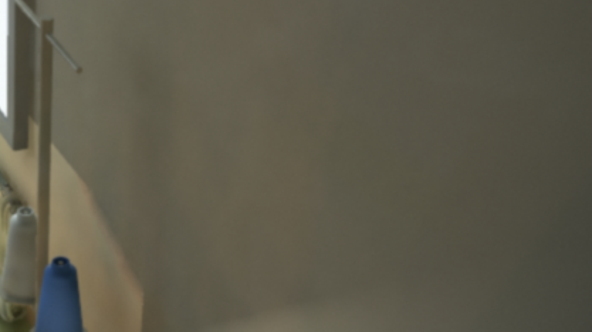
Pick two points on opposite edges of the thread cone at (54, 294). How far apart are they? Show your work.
Actual size ≈ 4.7 cm
Edges: (41, 294), (79, 294)
Size in the image = 79 - 41 = 38 px
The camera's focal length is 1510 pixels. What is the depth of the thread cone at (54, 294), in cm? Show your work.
Depth = focal length * actual size / size in the image = 1510 * 4.7 / 38 = 186.8 cm
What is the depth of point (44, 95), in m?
1.796
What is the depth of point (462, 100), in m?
1.189
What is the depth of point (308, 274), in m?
1.461
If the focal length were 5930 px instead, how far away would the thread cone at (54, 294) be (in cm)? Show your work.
Depth = focal length * actual size / size in the image = 5930 * 4.7 / 38 = 733.4 cm
